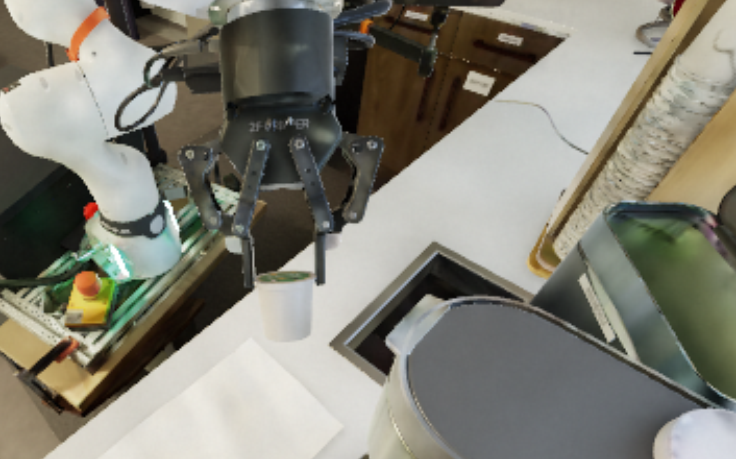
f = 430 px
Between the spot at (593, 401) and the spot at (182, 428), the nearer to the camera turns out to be the spot at (593, 401).
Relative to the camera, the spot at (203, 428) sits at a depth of 48.8 cm.
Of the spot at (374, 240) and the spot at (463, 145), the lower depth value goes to the spot at (374, 240).
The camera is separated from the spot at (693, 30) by 62.9 cm.
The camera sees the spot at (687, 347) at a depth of 56.8 cm.
